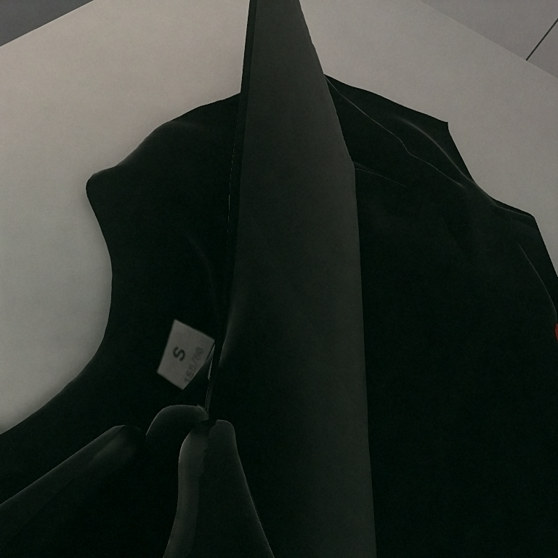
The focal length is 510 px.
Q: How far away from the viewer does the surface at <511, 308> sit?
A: 29.8 cm or so.
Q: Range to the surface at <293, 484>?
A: Roughly 11.4 cm.
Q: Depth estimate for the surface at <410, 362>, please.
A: It's 24.1 cm away.
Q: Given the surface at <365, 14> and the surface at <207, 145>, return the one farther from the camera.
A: The surface at <365, 14>.
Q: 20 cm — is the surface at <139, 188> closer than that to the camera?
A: no
